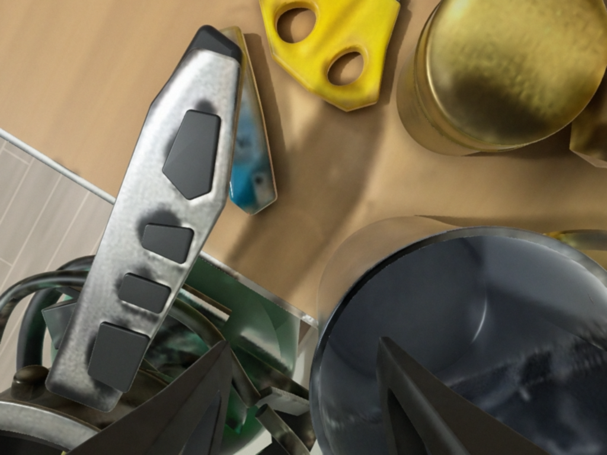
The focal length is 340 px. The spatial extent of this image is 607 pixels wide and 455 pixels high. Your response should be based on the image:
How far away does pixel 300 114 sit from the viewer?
0.174 meters

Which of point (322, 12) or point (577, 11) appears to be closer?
point (577, 11)

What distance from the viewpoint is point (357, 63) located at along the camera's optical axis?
0.171m

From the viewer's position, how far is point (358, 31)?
0.528ft

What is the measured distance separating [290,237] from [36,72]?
158 millimetres

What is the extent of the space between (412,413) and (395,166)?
0.127 m

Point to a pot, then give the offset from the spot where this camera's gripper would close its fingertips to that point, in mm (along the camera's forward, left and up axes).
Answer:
(147,215), offset (14, 57, 46)

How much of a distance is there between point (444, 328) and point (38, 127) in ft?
0.796

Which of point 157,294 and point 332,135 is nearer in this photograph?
point 157,294

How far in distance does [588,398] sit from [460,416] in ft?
0.288

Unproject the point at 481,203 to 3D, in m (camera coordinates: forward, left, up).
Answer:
(0.177, -0.094, 0.013)

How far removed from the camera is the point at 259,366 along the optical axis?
1.106 feet

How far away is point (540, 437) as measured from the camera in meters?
0.122

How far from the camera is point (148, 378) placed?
0.218m

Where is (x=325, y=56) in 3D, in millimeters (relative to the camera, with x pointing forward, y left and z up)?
(163, -11, 83)

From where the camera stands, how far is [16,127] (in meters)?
0.179

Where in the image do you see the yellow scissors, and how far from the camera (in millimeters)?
[367, 26], 160 millimeters

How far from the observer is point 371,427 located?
0.139 m

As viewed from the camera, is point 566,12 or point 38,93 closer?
point 566,12
